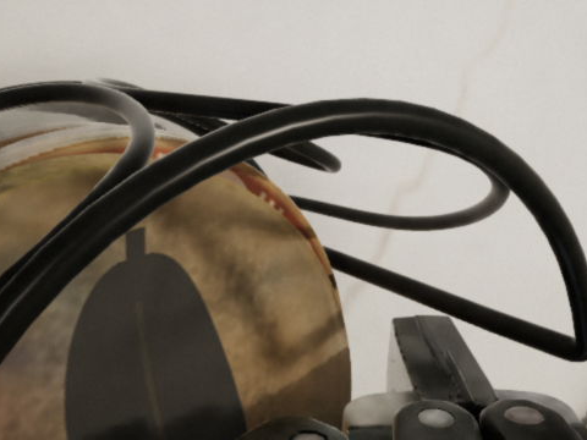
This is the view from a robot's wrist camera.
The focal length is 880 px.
1. How far are the surface at (55, 344) and the surface at (295, 47) from each other (centimeters)?
Around 9.0cm.
2. The surface at (365, 192) vs the surface at (14, 289), which is nearer the lens?
The surface at (14, 289), I think.
3. How much is the distance from the surface at (365, 192) to the surface at (14, 289) (centimeters)?
I get 14.5cm.
4. Tell me how far it is between the surface at (220, 362) and the surface at (25, 276). [centimeters]
Close to 7.3cm.
